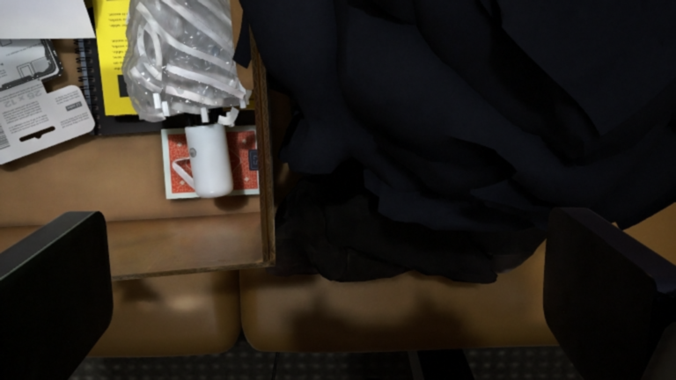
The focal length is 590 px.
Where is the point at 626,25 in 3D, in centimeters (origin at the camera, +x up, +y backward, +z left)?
(5.4, -19.4, -9.5)

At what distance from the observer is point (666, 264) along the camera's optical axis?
3.00 inches

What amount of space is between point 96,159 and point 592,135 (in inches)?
18.46

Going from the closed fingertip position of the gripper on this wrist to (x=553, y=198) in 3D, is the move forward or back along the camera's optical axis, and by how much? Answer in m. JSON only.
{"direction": "forward", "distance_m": 0.139}

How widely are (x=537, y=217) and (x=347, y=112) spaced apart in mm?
111

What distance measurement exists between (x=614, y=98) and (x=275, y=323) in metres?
0.49

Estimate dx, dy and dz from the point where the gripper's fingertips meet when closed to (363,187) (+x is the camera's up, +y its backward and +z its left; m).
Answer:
(0.013, -0.363, -0.023)

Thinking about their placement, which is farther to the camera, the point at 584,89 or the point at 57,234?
the point at 584,89

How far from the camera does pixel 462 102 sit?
0.25 m

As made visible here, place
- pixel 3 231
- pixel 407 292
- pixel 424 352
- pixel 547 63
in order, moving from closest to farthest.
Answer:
pixel 547 63 < pixel 3 231 < pixel 407 292 < pixel 424 352

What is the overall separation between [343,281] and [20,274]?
19.18 inches

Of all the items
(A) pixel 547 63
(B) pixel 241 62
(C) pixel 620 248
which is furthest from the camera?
(B) pixel 241 62

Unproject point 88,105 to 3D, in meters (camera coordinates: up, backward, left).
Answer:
(0.077, -0.542, 0.230)

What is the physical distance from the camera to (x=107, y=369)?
1.15 metres

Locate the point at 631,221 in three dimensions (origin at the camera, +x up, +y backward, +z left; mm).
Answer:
(-16, -309, -154)

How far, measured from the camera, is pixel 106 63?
515mm

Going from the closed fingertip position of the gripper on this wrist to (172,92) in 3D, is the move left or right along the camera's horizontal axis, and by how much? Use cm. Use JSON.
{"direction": "left", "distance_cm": 12.6}

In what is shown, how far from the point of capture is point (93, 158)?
0.56 meters

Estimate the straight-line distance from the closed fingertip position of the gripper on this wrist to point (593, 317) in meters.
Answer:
0.05

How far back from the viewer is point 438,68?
0.25m

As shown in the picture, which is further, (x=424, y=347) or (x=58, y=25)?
(x=424, y=347)

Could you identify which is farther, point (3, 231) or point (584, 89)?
point (3, 231)

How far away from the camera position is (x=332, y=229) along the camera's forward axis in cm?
46.9

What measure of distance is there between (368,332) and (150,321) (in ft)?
0.77

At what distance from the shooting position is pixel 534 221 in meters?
0.28

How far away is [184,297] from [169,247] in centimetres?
24.8

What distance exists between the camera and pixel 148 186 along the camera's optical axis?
565 millimetres
